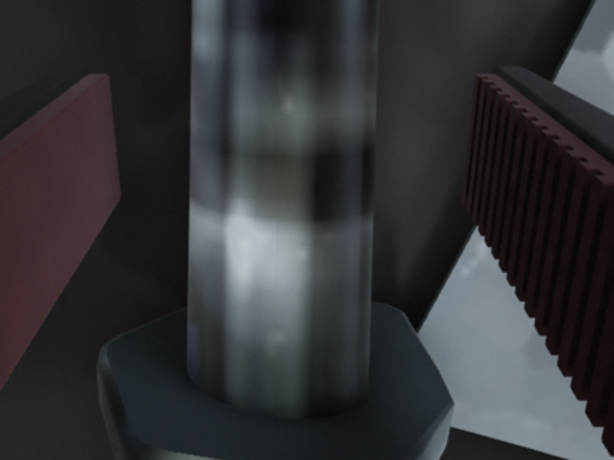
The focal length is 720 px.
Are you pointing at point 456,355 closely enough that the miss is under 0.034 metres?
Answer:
no
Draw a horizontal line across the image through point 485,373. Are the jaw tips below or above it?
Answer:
above
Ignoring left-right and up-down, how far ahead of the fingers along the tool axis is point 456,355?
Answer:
0.015 metres
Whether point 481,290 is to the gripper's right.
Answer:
yes
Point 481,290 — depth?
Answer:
0.149 metres
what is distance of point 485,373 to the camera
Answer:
0.158 metres
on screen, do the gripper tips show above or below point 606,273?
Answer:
above
